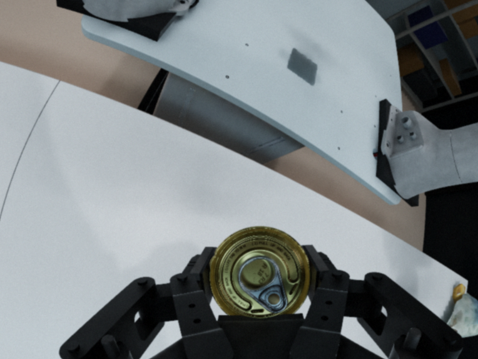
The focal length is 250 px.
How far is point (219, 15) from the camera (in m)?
0.303
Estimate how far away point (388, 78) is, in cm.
56.8
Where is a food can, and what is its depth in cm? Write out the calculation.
Location: (282, 276)
Edge pixels: (208, 272), (310, 272)
Apparent size = 310 − 208 = 102 px
Actual size ≈ 5.2 cm
Distance = focal length × actual size ÷ apparent size = 250 × 5.2 ÷ 102 = 12.7 cm
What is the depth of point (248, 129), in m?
0.655
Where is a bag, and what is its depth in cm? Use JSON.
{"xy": [472, 310], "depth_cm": 64.5}
